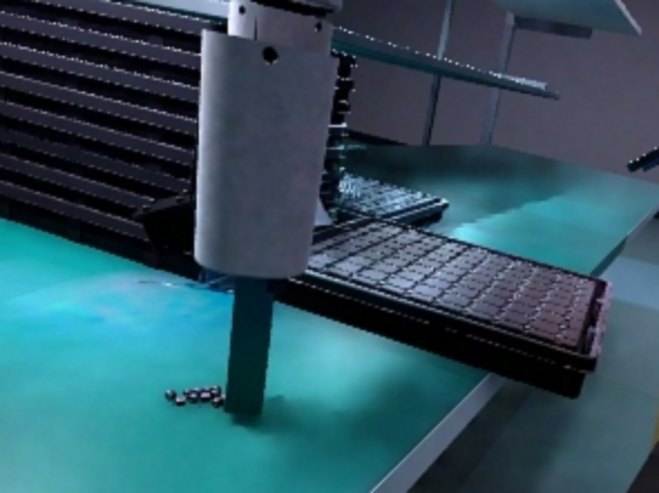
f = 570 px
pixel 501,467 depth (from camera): 54.5 inches
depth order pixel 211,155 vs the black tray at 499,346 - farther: the black tray at 499,346
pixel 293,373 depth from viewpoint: 15.0 inches
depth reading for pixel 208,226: 9.1 inches
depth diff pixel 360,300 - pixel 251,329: 5.3 inches
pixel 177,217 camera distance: 11.6 inches
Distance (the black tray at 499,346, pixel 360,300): 4.4 inches
